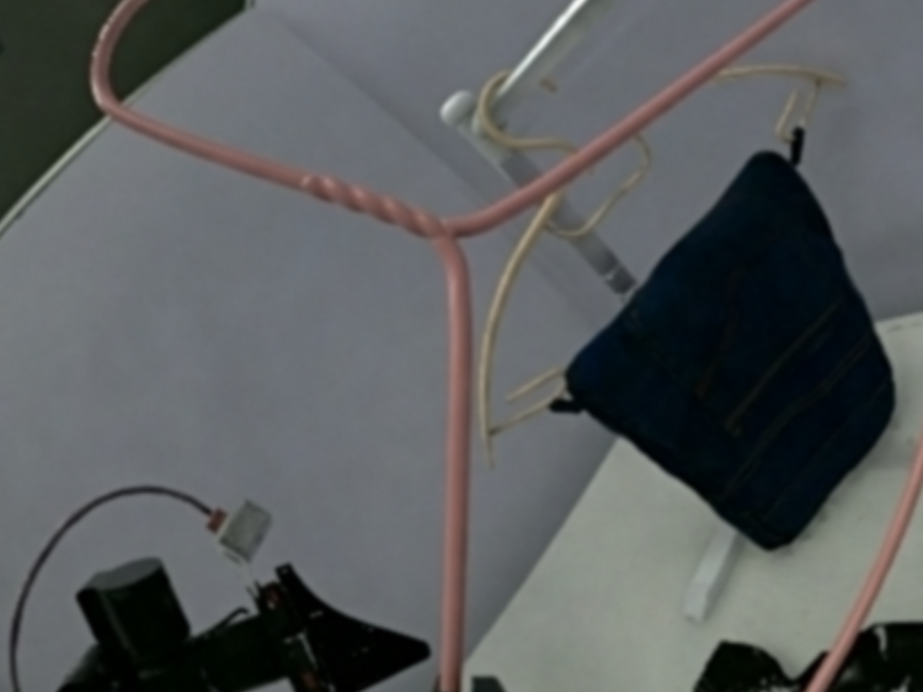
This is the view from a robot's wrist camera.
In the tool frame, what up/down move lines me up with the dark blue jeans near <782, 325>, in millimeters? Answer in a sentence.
In the end effector's frame, the vertical correction needed to align with the dark blue jeans near <782, 325> is 35 millimeters down.
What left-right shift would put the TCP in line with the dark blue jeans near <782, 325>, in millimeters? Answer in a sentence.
The horizontal offset in the image from the tool tip to the dark blue jeans near <782, 325> is 246 millimeters to the right.
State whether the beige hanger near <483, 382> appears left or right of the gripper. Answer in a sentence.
With the gripper as reference, the beige hanger near <483, 382> sits to the right.
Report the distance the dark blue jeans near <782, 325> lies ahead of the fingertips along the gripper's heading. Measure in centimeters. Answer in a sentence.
The gripper's remaining advance to be level with the dark blue jeans near <782, 325> is 27.4 centimeters.
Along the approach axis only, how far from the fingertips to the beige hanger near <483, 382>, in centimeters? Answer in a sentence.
Looking down the gripper's axis, the fingertips are behind the beige hanger near <483, 382> by 29.9 centimeters.
